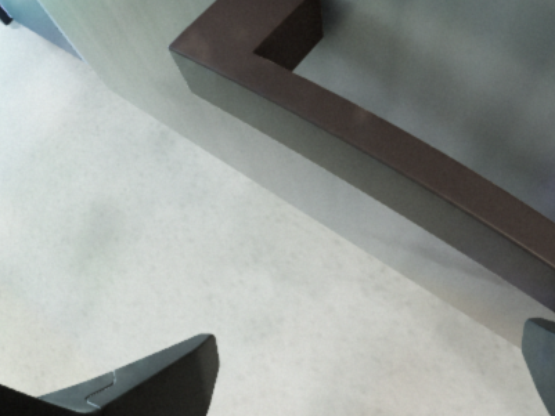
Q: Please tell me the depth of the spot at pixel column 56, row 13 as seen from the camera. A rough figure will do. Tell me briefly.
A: 28 centimetres or so.
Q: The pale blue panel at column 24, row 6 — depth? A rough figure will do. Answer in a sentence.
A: I'd say 78 centimetres.
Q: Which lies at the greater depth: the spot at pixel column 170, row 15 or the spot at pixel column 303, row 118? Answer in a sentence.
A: The spot at pixel column 170, row 15, it's more distant.
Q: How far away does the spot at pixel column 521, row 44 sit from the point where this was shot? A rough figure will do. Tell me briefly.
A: Approximately 7 centimetres.
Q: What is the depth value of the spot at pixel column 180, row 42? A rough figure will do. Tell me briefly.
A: Close to 10 centimetres.
